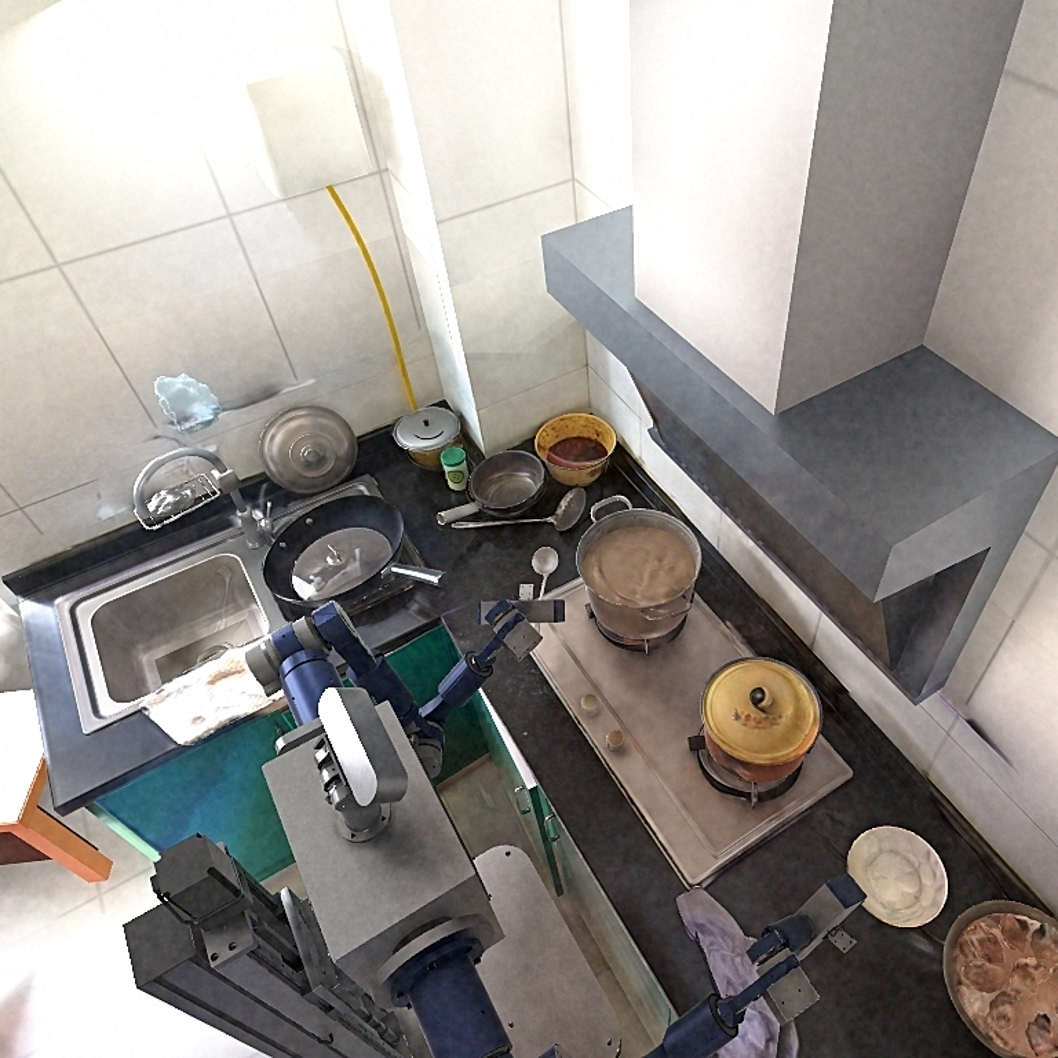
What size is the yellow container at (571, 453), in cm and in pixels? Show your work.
Real size: about 20.1 cm
Edge pixels: (538, 432), (608, 462)
Apparent size = sqrt((608 - 538)^2 + (462 - 432)^2) = 76 px
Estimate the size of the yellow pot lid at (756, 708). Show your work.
Real size: about 20.7 cm
Edge pixels: (720, 672), (801, 753)
Apparent size = sqrt((801 - 720)^2 + (753 - 672)^2) = 115 px
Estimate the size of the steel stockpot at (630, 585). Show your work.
Real size: about 27.7 cm
Edge pixels: (614, 633), (658, 511)
Apparent size = sqrt((658 - 614)^2 + (633 - 511)^2) = 130 px
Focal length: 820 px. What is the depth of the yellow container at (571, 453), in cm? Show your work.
Distance from the camera = focal length * real size / apparent size = 820 * 20.1 / 76 = 216.9 cm
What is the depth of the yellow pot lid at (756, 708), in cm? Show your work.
Distance from the camera = focal length * real size / apparent size = 820 * 20.7 / 115 = 147.6 cm
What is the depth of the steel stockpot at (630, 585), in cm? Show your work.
Distance from the camera = focal length * real size / apparent size = 820 * 27.7 / 130 = 174.7 cm
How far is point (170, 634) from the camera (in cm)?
207.1
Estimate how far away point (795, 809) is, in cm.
154.4
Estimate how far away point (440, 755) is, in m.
1.469
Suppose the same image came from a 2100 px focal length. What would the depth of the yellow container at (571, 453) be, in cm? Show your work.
Distance from the camera = focal length * real size / apparent size = 2100 * 20.1 / 76 = 555.4 cm
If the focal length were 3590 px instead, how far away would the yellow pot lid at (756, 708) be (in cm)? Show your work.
Distance from the camera = focal length * real size / apparent size = 3590 * 20.7 / 115 = 646.2 cm
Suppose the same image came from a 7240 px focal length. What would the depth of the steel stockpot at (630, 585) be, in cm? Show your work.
Distance from the camera = focal length * real size / apparent size = 7240 * 27.7 / 130 = 1542.7 cm
